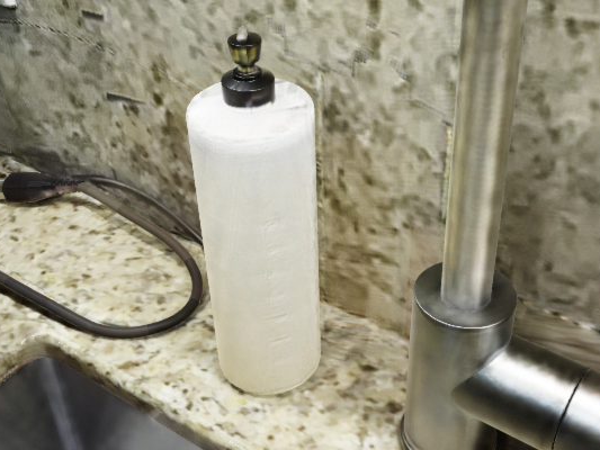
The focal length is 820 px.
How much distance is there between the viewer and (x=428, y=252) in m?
0.45

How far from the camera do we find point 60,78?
0.58m

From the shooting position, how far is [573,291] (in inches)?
16.11

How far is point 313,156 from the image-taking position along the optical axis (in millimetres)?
398

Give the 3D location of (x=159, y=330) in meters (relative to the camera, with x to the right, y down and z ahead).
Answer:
(-0.088, 0.066, 0.512)

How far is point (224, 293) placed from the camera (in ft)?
1.41

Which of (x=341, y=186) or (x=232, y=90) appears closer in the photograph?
(x=232, y=90)

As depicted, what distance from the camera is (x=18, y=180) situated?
62.0 cm

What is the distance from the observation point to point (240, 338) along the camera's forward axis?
446 millimetres

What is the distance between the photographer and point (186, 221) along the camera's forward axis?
1.897ft

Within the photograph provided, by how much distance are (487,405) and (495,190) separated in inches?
4.24

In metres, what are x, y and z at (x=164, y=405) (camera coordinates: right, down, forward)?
(-0.078, 0.104, 0.472)

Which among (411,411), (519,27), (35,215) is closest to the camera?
(519,27)

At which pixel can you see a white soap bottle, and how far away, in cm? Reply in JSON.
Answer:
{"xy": [258, 348], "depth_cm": 44.7}

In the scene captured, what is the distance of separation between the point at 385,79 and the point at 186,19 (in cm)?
13.3

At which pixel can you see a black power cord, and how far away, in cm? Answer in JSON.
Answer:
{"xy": [15, 189], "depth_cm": 61.7}

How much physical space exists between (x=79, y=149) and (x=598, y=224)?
1.263ft

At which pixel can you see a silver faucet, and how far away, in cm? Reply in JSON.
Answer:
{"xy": [498, 62], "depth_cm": 30.0}

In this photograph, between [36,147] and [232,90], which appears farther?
[36,147]

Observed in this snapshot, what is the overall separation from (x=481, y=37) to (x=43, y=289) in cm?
36.7
